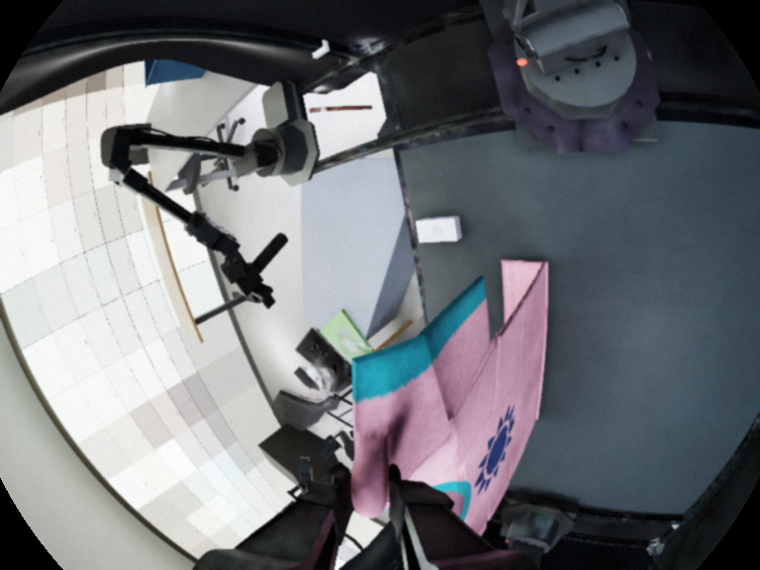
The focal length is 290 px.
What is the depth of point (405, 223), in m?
1.081
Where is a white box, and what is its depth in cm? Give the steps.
Location: (437, 228)
Edge pixels: (417, 231), (461, 228)
Size in pixels = √((461 - 417)² + (231 - 228)²) = 44 px
True size ≈ 7.1 cm
Depth = focal length · true size / size in pixels = 290 · 7.1 / 44 = 46.8 cm
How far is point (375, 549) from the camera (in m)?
0.684
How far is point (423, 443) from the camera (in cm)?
12.4
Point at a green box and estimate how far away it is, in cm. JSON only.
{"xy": [343, 328], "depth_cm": 143.6}
